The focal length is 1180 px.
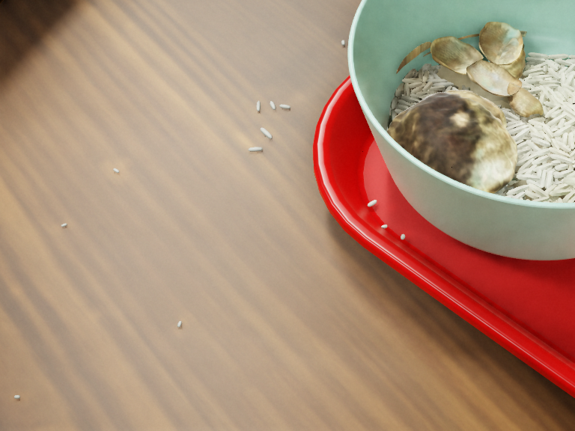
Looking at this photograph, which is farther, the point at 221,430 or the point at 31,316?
the point at 31,316

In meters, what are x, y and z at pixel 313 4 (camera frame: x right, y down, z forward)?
(0.010, -0.080, 0.449)

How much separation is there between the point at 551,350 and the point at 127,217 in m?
0.146

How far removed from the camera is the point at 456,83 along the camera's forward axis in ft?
1.325

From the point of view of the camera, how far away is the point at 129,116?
1.384ft

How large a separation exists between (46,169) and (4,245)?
33 mm

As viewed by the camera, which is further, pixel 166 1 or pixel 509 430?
pixel 166 1

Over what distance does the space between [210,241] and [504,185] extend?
9.7 centimetres

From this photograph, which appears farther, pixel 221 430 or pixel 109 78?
pixel 109 78

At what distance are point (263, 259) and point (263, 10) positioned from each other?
0.114m

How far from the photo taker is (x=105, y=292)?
37.9cm

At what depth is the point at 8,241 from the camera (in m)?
0.393

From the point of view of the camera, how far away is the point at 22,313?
1.235ft

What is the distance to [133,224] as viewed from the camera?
1.292 ft

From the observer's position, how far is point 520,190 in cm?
36.7

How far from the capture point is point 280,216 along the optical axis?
1.284ft

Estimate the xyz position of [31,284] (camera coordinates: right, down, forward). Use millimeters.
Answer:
(-83, 22, 383)

